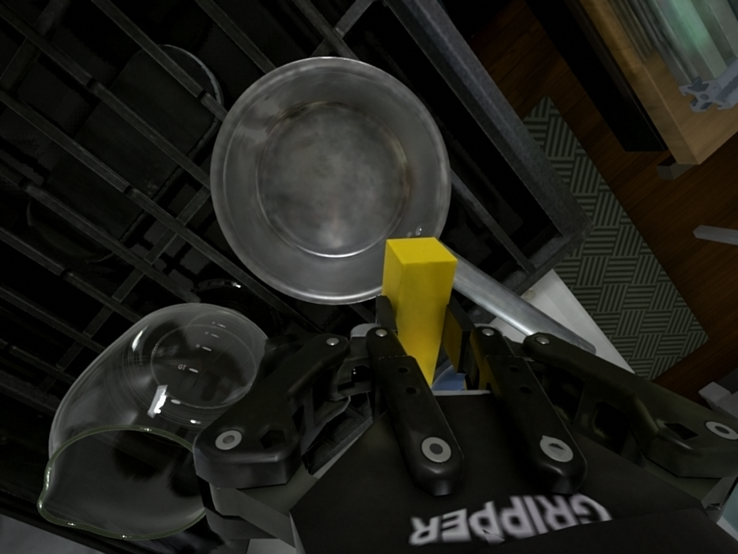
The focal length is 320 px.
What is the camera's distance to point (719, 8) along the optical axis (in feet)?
0.959

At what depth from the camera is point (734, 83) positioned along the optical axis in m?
0.325

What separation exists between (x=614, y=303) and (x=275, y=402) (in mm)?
1829

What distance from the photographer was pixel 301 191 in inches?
11.02

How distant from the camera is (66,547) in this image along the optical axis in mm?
287

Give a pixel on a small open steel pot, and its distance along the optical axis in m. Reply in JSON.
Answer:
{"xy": [333, 138], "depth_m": 0.268}

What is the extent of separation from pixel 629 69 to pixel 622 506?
462 millimetres

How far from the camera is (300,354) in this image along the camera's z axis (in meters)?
0.108

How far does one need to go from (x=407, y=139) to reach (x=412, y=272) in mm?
149

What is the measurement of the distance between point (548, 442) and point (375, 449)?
38 mm

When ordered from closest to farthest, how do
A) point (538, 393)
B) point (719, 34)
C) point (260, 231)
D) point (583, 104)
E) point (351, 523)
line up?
point (351, 523)
point (538, 393)
point (260, 231)
point (719, 34)
point (583, 104)

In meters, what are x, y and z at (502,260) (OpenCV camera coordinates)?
(0.155, -0.019, 0.375)

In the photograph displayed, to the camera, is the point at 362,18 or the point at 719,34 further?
the point at 719,34

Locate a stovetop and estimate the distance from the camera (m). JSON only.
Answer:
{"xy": [416, 22], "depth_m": 0.252}

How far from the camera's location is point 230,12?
28.9 cm

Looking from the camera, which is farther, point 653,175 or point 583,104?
point 653,175

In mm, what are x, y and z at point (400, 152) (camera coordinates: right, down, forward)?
(27, -106, 276)

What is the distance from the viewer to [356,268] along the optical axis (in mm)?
279

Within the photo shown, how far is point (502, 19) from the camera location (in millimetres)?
1064
